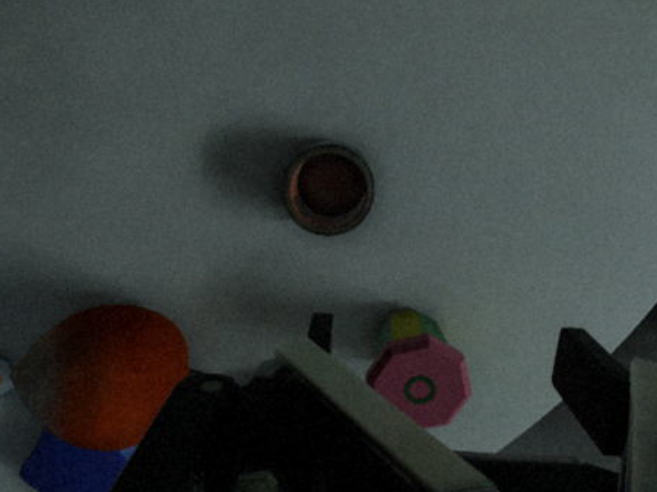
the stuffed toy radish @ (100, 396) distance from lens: 23.1 cm
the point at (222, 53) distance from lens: 25.2 cm
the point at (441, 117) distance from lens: 25.2 cm
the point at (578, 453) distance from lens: 103.3 cm
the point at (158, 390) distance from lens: 24.5 cm
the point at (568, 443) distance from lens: 106.2 cm
